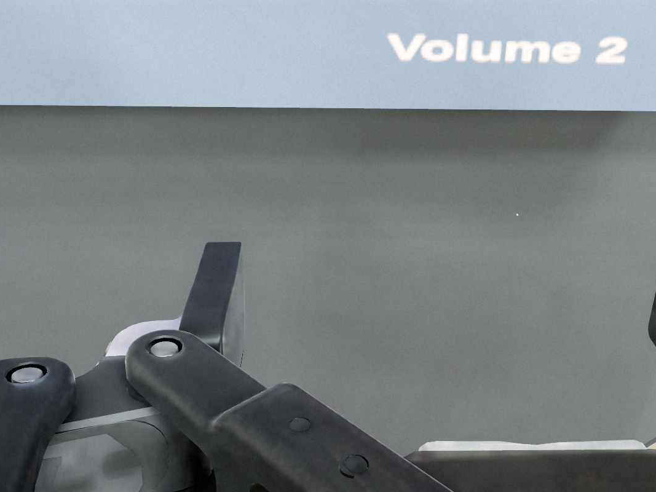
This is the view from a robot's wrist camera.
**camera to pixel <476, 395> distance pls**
In camera coordinates, pixel <476, 395> has a depth of 26.0 centimetres.

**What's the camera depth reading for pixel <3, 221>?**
Measured from the camera, pixel <3, 221> is 22.8 centimetres away.

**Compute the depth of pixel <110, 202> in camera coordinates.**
The distance between the lens and pixel <110, 202> is 22.6 centimetres.

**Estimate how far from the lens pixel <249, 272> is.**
The depth of pixel <249, 272> is 23.7 centimetres.

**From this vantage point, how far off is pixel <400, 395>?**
Pixel <400, 395> sits 25.8 centimetres from the camera.

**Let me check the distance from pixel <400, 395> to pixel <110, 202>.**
The distance separating pixel <400, 395> and pixel <110, 202> is roughly 11.3 centimetres.

